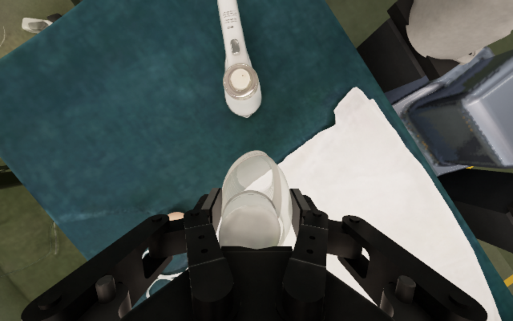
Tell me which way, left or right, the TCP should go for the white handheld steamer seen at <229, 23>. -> left
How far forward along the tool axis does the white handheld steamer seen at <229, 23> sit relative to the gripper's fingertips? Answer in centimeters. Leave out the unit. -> 21.6
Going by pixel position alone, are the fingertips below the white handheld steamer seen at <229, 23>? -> yes
